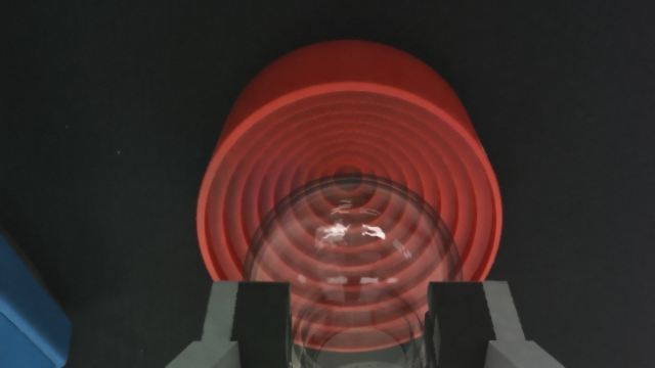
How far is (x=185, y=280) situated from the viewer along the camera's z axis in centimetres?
29.7

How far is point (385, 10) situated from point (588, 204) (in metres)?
0.107

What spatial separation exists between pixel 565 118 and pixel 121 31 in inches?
6.29

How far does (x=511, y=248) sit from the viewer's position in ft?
0.952

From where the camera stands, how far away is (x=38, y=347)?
270mm

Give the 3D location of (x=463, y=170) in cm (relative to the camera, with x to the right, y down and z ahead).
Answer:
(4.3, -0.4, 23.5)

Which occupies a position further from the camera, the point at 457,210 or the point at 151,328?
the point at 151,328

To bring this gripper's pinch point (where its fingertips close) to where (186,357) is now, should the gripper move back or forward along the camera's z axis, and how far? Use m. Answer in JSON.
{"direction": "back", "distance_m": 0.024}

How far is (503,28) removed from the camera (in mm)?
256

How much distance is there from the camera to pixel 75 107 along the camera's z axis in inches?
10.59

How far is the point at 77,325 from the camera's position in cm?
30.6

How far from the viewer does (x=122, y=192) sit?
11.11 inches

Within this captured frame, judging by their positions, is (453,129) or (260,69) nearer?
(453,129)

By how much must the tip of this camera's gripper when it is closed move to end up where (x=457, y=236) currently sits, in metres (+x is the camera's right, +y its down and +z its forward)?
(0.037, -0.006, 0.096)

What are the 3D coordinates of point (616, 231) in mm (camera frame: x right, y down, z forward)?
(111, 18, 287)

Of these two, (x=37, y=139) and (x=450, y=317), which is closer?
(x=450, y=317)

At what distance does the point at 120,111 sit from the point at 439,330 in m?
0.177

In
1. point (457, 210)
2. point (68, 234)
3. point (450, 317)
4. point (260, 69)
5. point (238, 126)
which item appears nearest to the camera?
point (450, 317)

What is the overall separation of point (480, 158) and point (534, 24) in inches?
2.48

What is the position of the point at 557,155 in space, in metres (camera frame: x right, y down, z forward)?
(0.084, -0.010, 0.274)

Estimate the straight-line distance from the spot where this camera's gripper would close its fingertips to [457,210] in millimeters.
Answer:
101

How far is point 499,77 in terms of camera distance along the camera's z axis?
0.263m

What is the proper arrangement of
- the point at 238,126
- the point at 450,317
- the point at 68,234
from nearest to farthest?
the point at 450,317, the point at 238,126, the point at 68,234

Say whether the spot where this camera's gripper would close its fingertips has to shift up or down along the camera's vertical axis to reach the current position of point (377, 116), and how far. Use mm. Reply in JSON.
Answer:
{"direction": "up", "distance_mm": 44}

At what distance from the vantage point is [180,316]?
30.4 cm

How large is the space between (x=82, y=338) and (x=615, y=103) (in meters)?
0.228
